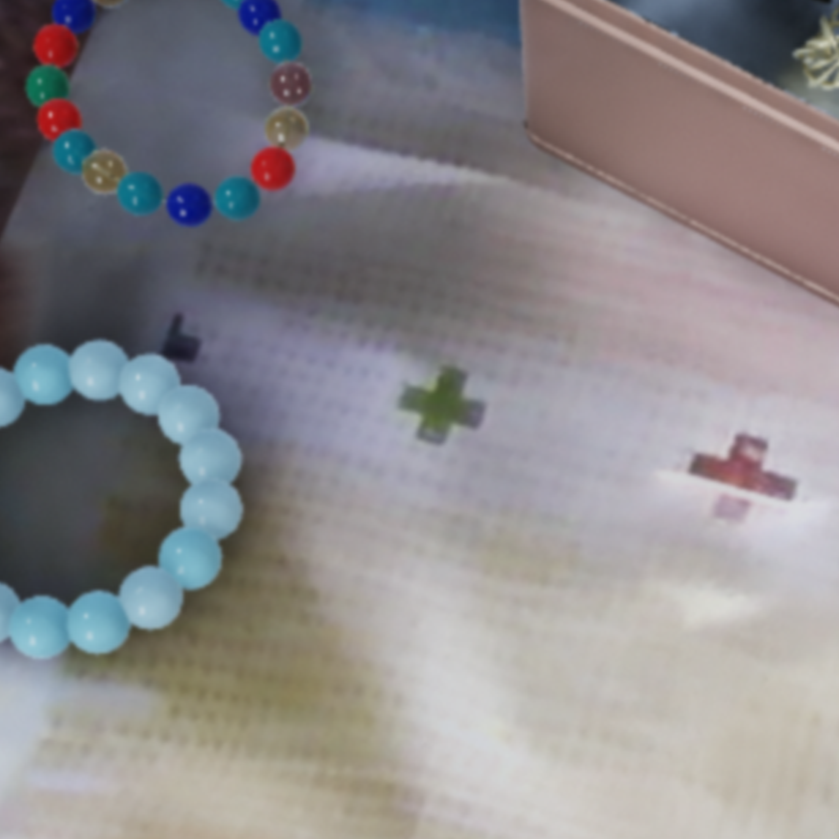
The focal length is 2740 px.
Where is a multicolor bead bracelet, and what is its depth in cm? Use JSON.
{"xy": [282, 39], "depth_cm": 59.1}
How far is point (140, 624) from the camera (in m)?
0.542
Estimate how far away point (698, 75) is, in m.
0.531
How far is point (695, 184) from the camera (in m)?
0.569
